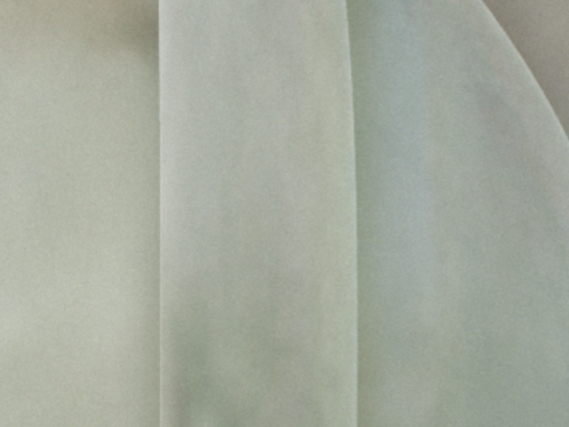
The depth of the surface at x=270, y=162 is 9.0 cm.
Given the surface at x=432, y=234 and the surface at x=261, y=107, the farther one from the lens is the surface at x=432, y=234.
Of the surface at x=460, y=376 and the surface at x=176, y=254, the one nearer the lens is the surface at x=176, y=254.
